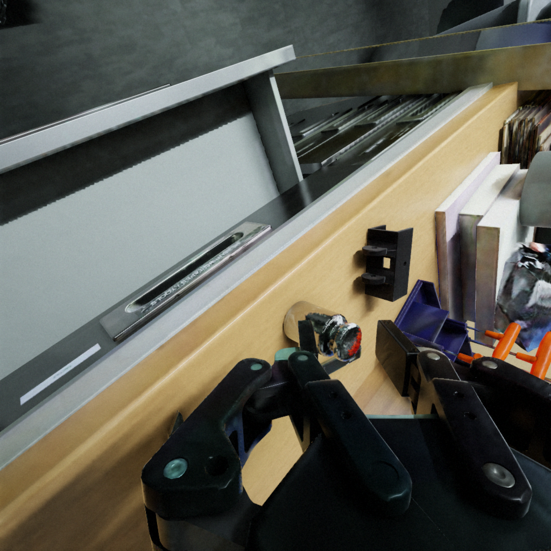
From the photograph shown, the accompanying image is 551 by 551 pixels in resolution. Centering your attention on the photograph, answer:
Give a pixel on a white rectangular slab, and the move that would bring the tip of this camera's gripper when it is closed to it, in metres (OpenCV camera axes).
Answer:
[495, 247], offset (0.260, -0.070, 0.244)

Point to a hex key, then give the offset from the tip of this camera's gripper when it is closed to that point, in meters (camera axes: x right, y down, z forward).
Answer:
(504, 343), offset (0.240, 0.050, 0.202)

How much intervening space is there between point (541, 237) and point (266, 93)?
577mm

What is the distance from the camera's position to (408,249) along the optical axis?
0.326 meters

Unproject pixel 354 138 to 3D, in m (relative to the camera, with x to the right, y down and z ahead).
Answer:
(0.145, -0.250, 0.557)

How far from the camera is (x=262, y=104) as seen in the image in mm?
457

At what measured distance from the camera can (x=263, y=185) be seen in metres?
0.525

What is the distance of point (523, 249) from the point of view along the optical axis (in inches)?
17.99

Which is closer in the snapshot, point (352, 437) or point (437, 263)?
point (352, 437)

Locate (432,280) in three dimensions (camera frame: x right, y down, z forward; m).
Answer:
(0.246, 0.008, 0.479)

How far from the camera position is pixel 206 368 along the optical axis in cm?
23.1

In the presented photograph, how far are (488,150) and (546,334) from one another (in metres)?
0.312

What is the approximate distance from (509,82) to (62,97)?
1.080 metres

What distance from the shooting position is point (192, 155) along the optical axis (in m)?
0.433

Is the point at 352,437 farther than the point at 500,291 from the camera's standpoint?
No

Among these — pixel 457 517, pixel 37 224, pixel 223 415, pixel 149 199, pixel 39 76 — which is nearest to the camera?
pixel 457 517

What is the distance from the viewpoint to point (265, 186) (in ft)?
1.730

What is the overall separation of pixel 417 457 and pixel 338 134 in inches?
25.38

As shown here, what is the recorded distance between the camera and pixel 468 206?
452 mm

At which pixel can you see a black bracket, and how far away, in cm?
(382, 277), 31.9 cm
